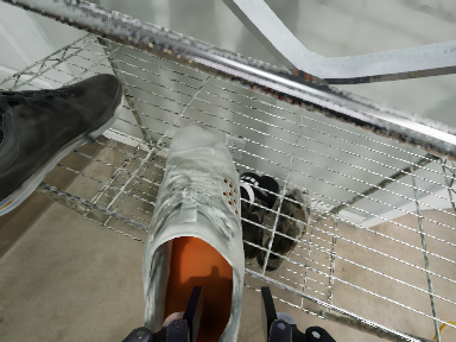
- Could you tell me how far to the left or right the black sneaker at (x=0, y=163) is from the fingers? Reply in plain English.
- Best guess: 0.263 meters left.
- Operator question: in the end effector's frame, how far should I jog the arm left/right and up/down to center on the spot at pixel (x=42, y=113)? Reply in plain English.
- You'd move 0.249 meters left and 0.180 meters up.
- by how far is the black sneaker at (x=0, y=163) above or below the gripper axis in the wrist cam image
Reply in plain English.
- Should be 0.114 meters up.
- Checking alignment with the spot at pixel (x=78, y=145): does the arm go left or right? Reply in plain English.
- From what I can see, left.
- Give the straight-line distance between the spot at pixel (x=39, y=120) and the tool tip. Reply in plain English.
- Roughly 0.313 meters.
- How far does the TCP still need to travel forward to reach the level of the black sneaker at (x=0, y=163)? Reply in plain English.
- It's 0.054 meters.
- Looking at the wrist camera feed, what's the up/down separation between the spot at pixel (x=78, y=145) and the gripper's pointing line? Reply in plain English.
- The spot at pixel (x=78, y=145) is 0.147 meters up.
